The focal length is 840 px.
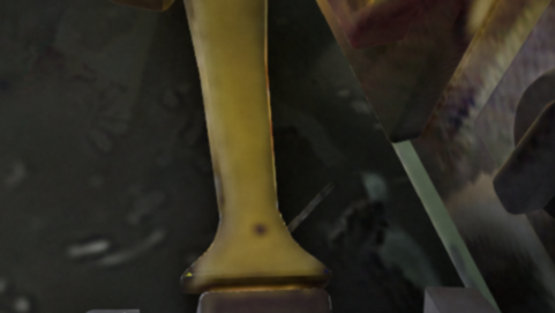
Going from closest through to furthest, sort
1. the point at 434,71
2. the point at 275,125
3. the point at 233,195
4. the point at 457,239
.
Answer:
the point at 434,71 < the point at 457,239 < the point at 233,195 < the point at 275,125

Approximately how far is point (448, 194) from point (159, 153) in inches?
2.71

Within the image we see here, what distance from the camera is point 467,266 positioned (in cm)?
14.2

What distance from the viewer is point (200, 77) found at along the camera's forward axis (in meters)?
0.192

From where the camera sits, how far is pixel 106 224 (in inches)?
6.67

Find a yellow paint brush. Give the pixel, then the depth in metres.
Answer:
(245, 296), 0.154 metres

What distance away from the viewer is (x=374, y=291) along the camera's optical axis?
0.560 ft

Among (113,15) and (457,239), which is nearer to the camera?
(457,239)

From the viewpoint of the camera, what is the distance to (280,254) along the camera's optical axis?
162mm

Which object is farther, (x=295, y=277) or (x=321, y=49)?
(x=321, y=49)

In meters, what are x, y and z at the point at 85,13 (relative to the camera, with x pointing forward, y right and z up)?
(0.197, -0.045, 0.034)

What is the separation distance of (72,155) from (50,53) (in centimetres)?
2.8

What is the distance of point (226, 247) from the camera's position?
161 millimetres

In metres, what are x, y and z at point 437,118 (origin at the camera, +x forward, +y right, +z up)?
(0.134, 0.025, 0.006)

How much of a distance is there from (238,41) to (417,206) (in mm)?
54

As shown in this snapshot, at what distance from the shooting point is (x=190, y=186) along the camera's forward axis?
177mm

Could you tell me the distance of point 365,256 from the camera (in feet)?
0.573

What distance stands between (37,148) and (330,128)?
0.064m
